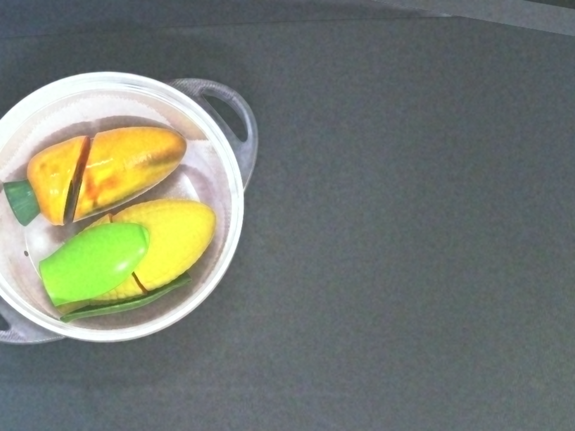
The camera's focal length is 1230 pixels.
(1) i need the depth for the yellow-orange toy vegetable at (60, 186)
A rough figure will do.
Solution: 54 cm
(2) i need the depth for point (314, 41)
A rough figure will do.
Solution: 60 cm
(3) i need the depth for point (443, 194)
A rough figure will do.
Solution: 59 cm
(4) i need the depth for point (147, 37)
A rough figure will do.
Solution: 59 cm
(5) i need the depth for point (511, 318)
A rough figure will do.
Solution: 58 cm
(6) i need the depth for point (154, 152)
A rough figure will do.
Solution: 55 cm
(7) What's the camera's distance to point (568, 134)? A rough figure will do.
Solution: 60 cm
